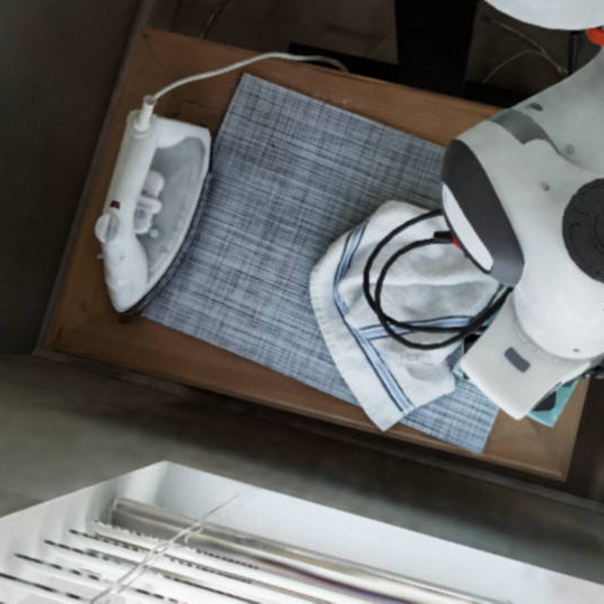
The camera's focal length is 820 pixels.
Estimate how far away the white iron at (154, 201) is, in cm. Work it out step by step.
Actual size ≈ 24.4 cm
Edges: (121, 317), (178, 120)
Size in the image = √((178 − 121)² + (317 − 120)²) = 205 px
Depth = focal length × actual size ÷ size in the image = 820 × 24.4 ÷ 205 = 97.6 cm
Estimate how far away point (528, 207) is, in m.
0.522
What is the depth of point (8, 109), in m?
1.294
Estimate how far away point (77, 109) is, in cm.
151.5
